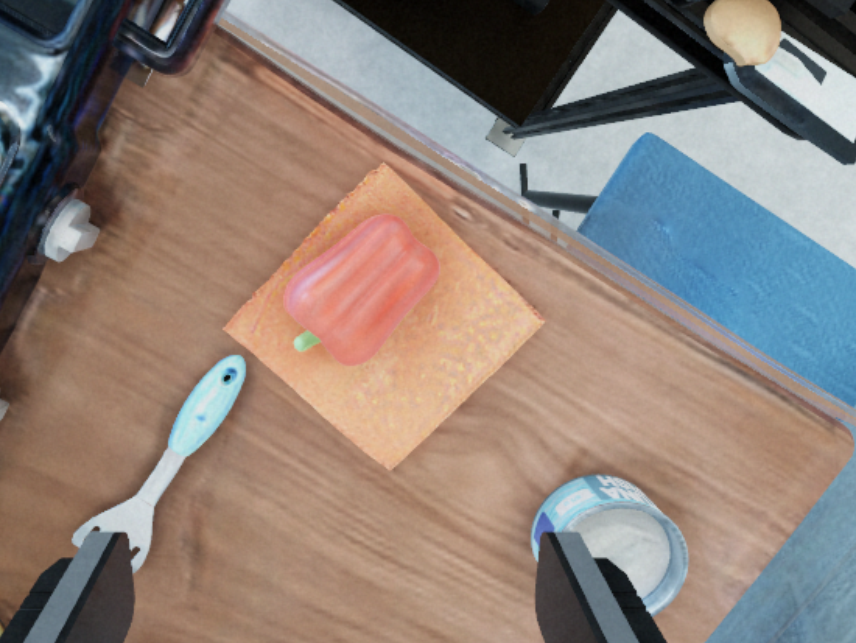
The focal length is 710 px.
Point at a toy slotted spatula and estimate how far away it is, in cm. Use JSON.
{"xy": [128, 516], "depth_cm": 34.0}
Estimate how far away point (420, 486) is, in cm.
35.5
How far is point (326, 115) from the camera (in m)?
0.316
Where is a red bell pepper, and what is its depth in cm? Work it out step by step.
Pixel: (372, 293)
Edge pixels: (297, 350), (415, 238)
Apparent size = √((415 − 297)² + (350 − 238)²) = 163 px
True size ≈ 6.8 cm
Distance = focal length × true size / apparent size = 710 × 6.8 / 163 = 29.6 cm
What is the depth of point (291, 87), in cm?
31.3
